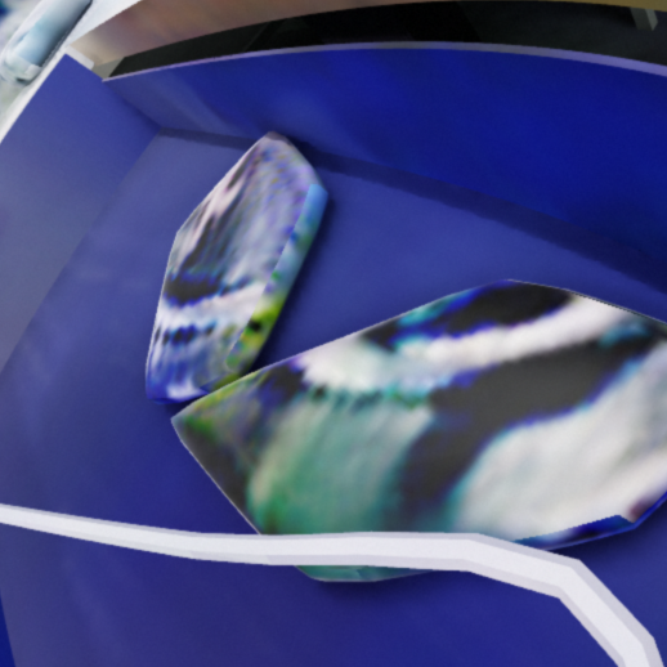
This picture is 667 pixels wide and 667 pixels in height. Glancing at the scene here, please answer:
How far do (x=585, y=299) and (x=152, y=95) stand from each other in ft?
1.093

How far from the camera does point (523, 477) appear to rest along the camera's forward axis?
0.116 metres

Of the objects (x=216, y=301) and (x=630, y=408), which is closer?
(x=630, y=408)

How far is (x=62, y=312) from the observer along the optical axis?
0.392 m

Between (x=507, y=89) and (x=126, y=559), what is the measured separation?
0.225 m

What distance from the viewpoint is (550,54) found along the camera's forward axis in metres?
0.106

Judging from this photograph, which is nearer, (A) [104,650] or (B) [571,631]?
(B) [571,631]

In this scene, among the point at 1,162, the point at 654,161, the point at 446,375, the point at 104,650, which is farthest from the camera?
the point at 1,162

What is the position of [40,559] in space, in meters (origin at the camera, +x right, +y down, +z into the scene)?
(-0.160, 0.122, 0.256)

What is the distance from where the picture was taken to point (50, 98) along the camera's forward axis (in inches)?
15.01

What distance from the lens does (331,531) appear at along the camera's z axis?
0.456 ft

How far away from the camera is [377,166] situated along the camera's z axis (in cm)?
23.7

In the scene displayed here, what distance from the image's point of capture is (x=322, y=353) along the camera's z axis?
6.82 inches

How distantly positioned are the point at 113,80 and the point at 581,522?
0.413 meters

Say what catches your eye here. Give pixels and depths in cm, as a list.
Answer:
- marbled angular slab [233,314]: 21.5 cm

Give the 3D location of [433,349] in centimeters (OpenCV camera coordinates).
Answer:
(2.7, 0.4, 14.7)

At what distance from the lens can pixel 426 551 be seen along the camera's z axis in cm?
8.1

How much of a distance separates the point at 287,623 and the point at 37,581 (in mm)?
180
